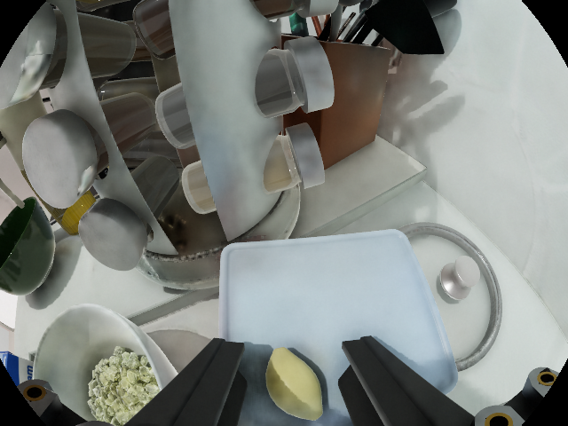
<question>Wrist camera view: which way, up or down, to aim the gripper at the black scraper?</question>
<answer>up</answer>
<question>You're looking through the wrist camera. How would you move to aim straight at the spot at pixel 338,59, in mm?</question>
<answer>right 46, then up 207</answer>
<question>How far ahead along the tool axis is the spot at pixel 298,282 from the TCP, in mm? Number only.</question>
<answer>32</answer>
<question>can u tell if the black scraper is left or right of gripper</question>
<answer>right</answer>
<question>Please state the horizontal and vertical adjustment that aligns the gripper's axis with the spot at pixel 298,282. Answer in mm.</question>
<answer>right 4, then up 28</answer>
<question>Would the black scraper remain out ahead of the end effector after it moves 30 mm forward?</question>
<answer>yes</answer>
